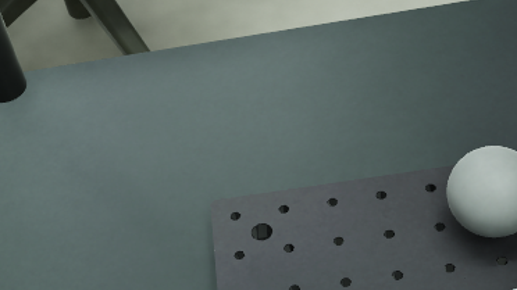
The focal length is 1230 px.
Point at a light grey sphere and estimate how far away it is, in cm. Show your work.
Position in the image: (494, 185)
Edge pixels: (494, 146), (494, 237)
Apparent size = 237 - 146 = 91 px
Real size ≈ 4.3 cm
Depth = focal length × real size / apparent size = 1230 × 4.3 / 91 = 58.1 cm
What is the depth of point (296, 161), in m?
0.674
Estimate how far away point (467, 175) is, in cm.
57.9
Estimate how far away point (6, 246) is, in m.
0.672
